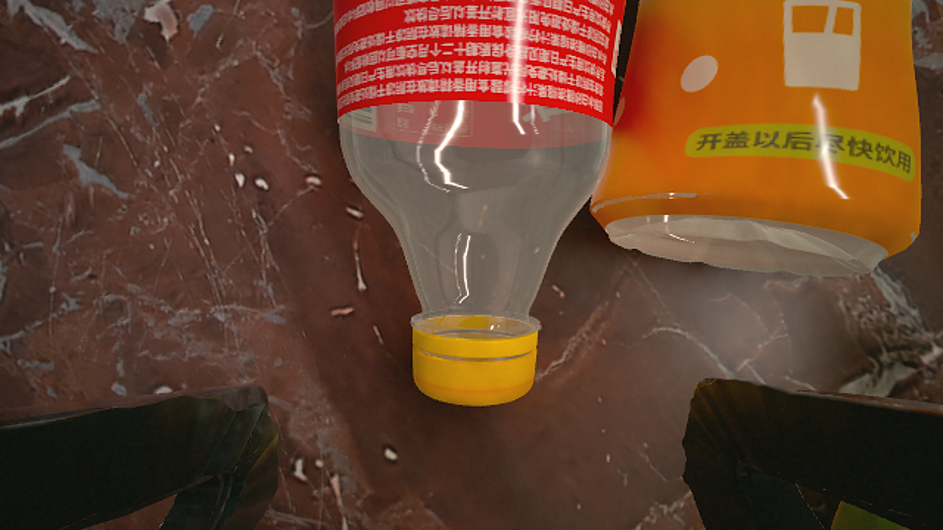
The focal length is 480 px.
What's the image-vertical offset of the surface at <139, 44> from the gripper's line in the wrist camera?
Target offset 7.4cm up.

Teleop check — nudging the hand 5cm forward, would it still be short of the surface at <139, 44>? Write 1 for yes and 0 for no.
1

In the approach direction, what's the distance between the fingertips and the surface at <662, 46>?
Still 3.7cm.

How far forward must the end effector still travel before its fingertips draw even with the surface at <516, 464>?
Close to 5.6cm.

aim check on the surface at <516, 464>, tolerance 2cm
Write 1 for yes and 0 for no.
0

